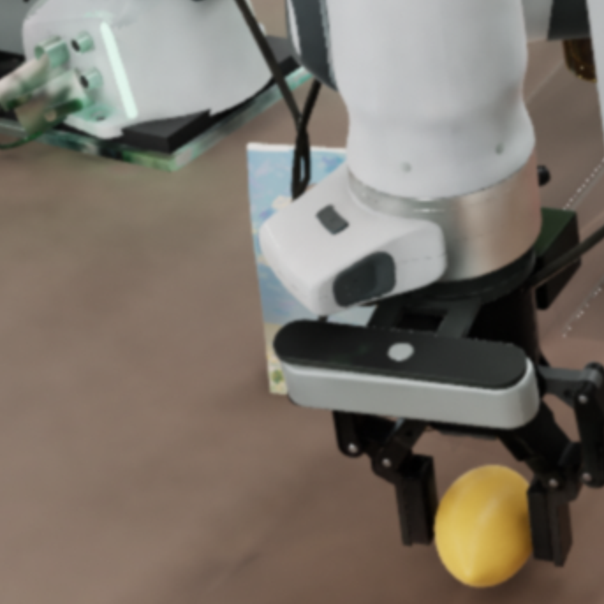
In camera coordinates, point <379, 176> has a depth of 1.1 meters.
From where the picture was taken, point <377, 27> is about 1.0 meters away.
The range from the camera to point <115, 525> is 1.4 meters.
